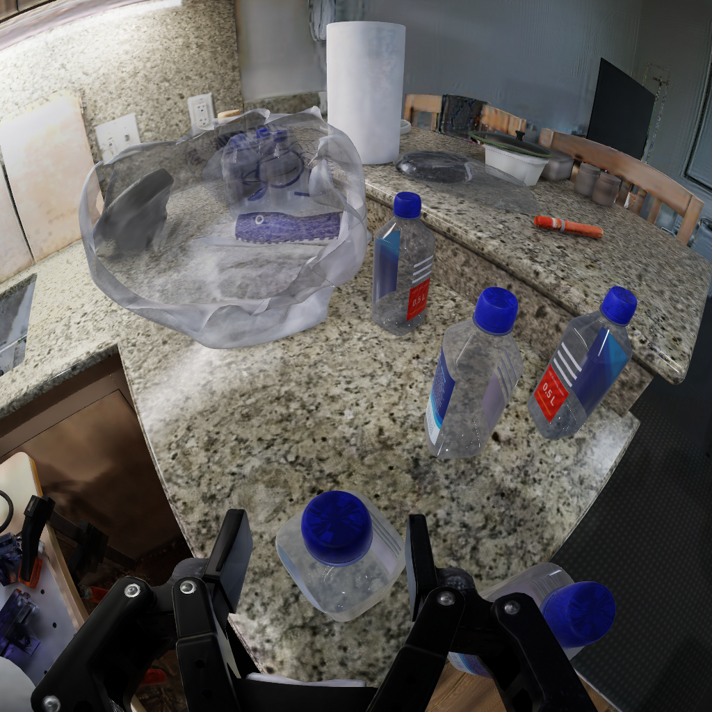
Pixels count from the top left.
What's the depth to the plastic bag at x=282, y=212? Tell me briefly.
About 607 millimetres from the camera.
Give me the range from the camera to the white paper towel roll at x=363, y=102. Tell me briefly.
Roughly 552 millimetres from the viewpoint.
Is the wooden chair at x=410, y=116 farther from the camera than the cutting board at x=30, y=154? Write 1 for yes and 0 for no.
1
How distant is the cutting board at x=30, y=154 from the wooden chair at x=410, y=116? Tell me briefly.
About 1184 millimetres.
